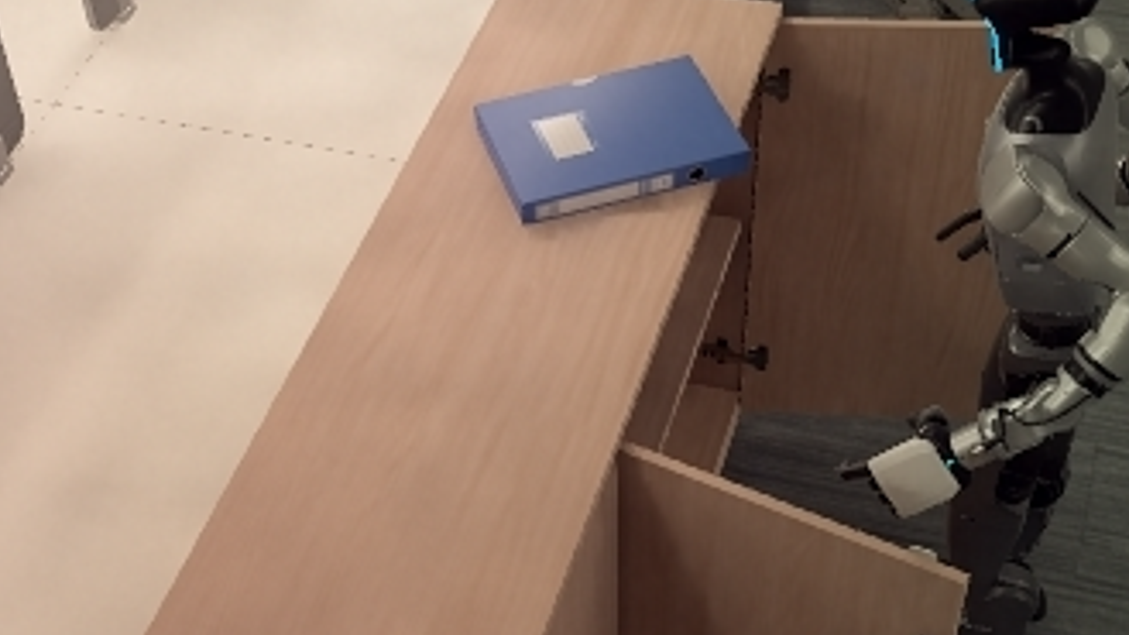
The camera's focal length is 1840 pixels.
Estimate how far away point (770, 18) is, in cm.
268.5
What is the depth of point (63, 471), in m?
2.376
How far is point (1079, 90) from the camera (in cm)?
212.9
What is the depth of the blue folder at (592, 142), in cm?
252.5
